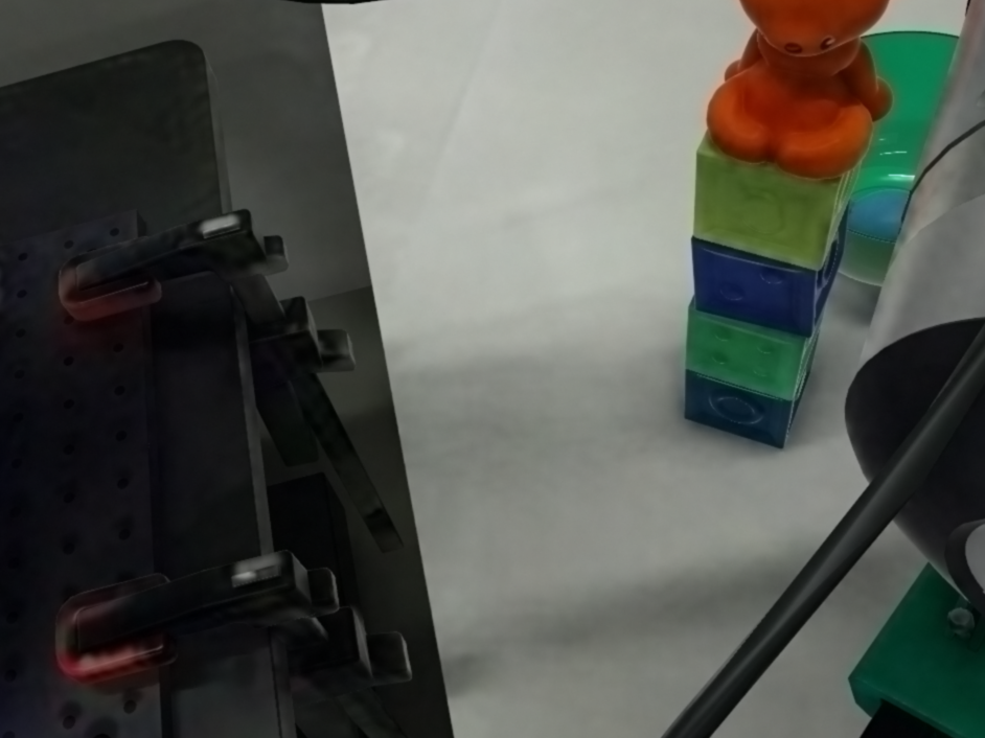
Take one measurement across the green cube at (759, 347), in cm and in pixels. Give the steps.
Actual span ≈ 6.4 cm
Endpoints: (685, 342), (811, 351)
Apparent span = √((811 − 685)² + (351 − 342)²) = 126 px
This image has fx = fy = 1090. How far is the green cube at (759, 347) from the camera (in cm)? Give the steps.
Distance from the camera = focal length × actual span / apparent span = 1090 × 6.4 / 126 = 55.4 cm
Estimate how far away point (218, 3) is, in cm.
106.9
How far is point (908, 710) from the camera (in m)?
0.262
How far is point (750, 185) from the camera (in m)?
0.423
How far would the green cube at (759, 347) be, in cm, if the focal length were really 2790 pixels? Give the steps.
Distance from the camera = focal length × actual span / apparent span = 2790 × 6.4 / 126 = 141.7 cm
